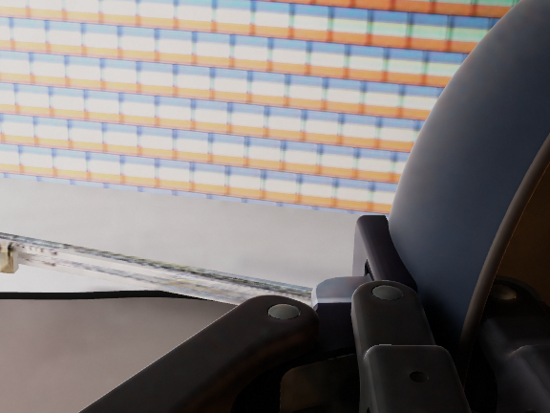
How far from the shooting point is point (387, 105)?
844 mm

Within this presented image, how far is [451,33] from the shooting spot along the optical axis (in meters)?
0.808

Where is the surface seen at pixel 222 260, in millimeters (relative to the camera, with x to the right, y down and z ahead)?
(-81, 84, 1129)

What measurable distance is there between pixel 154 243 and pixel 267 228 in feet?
0.594

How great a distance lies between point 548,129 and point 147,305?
100.0cm

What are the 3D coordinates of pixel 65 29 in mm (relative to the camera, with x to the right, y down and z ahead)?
(-250, -212, 864)

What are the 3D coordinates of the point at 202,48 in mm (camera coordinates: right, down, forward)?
(-85, -186, 850)

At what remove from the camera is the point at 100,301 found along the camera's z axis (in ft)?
3.519

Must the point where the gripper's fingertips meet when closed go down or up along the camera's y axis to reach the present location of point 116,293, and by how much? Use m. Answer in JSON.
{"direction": "down", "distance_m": 0.121}

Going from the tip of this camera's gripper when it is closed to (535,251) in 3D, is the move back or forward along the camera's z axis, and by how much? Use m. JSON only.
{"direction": "forward", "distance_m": 0.038}

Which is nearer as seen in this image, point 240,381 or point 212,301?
point 240,381

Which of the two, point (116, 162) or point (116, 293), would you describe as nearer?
point (116, 162)

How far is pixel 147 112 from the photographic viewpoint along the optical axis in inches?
34.87

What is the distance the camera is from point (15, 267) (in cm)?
101.5

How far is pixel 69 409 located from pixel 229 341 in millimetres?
761

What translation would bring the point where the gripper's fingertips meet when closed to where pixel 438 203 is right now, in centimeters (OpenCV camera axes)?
(0.2, -1.1, -4.0)

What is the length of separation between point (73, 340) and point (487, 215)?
909 millimetres

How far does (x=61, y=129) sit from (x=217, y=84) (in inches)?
8.27

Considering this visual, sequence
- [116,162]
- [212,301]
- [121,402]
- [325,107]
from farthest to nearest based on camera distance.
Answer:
1. [212,301]
2. [116,162]
3. [325,107]
4. [121,402]

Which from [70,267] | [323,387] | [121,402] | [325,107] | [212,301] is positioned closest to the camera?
[121,402]

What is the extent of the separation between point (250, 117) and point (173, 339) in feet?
1.060

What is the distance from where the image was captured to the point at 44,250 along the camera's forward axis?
39.44 inches

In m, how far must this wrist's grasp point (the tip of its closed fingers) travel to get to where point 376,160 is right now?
0.708

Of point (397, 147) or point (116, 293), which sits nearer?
point (397, 147)

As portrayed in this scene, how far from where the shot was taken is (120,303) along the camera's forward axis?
1.071 m

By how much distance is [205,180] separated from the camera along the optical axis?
905 millimetres

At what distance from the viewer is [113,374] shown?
882 mm
